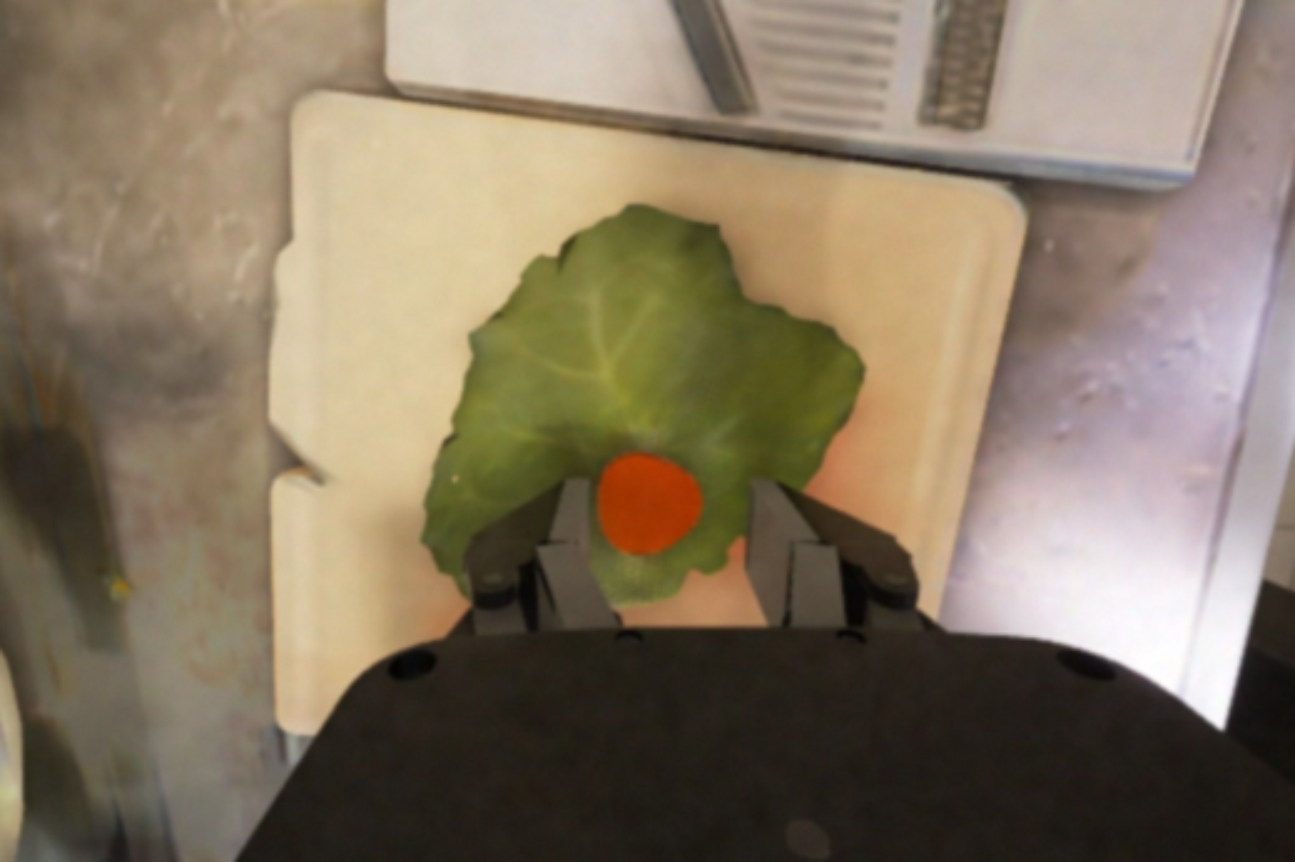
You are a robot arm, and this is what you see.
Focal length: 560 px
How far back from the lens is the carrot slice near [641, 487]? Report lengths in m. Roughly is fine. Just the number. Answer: 0.16
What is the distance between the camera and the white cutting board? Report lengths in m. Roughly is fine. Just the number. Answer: 0.16
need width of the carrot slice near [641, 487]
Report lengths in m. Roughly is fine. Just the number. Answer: 0.03
